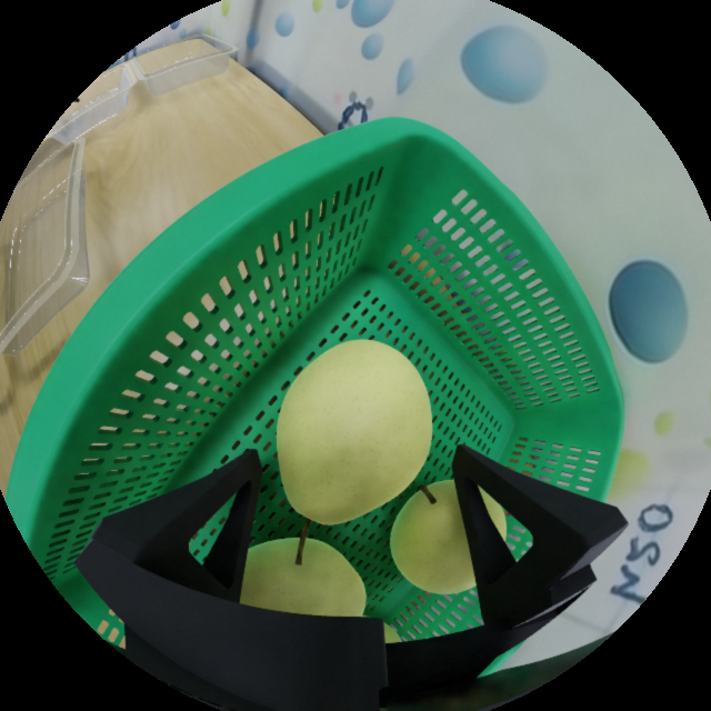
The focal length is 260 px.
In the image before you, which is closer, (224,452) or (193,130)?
(224,452)

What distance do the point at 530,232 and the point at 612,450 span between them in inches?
6.52

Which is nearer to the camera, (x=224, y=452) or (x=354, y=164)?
(x=354, y=164)

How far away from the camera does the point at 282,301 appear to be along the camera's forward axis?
0.368ft

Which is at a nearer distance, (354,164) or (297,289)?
(354,164)

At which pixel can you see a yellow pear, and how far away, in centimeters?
(342, 414), 8.9 centimeters

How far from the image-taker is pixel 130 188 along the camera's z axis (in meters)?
0.133

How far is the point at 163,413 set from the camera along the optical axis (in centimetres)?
7.7

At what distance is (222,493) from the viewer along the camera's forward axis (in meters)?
0.072

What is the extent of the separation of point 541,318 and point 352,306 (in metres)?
0.123

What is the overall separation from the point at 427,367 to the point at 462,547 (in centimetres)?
12.3

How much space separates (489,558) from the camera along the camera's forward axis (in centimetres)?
6.9

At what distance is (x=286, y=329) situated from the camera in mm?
140

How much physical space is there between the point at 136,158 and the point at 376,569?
0.415m

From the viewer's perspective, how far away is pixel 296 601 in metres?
0.074

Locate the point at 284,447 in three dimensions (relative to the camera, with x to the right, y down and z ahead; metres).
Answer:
(-0.028, 0.036, 0.096)

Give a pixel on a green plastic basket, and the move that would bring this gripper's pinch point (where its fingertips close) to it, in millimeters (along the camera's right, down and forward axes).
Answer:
(388, 219), offset (19, -127, 31)

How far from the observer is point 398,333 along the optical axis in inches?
7.10

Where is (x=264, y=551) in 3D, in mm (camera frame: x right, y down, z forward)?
(-45, 96, 98)
